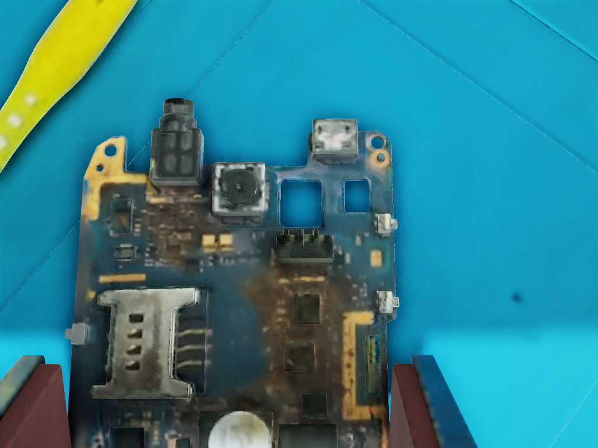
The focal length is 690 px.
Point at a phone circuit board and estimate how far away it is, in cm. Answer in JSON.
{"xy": [219, 308], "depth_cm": 11.8}
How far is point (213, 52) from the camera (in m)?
0.15
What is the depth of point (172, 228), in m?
0.12
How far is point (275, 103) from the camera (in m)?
0.14
